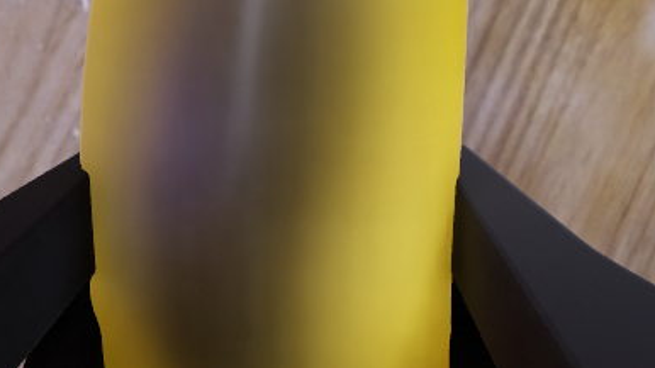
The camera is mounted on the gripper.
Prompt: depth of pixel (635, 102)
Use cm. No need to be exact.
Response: Pixel (635, 102) has a depth from the camera of 28 cm.

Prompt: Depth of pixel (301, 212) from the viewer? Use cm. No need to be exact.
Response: The z-distance from the camera to pixel (301, 212) is 8 cm.

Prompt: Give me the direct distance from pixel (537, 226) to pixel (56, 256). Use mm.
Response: Measured in 3D, the distance from pixel (537, 226) to pixel (56, 256) is 39 mm.

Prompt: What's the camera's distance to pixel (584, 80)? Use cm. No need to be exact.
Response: The camera sees pixel (584, 80) at a depth of 28 cm.

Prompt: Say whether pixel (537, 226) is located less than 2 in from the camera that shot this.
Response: No

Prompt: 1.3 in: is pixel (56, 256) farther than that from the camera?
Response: Yes

